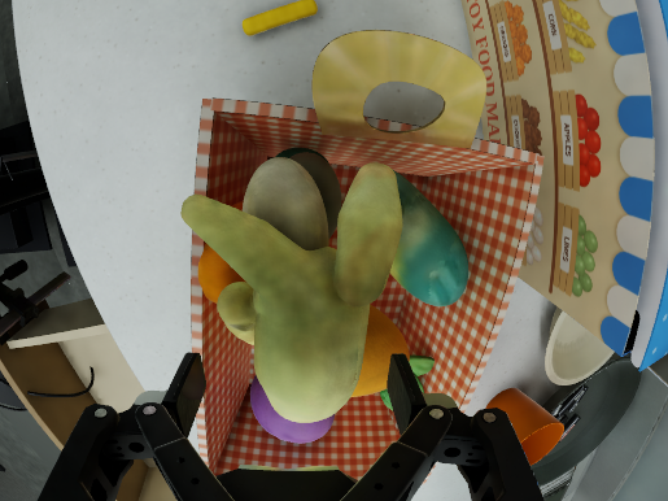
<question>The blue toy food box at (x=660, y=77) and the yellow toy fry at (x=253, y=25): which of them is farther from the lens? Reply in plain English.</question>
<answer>My answer is the yellow toy fry.</answer>
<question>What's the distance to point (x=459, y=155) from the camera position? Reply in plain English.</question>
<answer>Roughly 17.0 cm from the viewpoint.</answer>
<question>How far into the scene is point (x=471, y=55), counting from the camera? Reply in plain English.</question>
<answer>Its depth is about 23.3 cm.</answer>
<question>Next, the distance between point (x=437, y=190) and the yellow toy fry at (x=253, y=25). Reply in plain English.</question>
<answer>I get 17.9 cm.</answer>
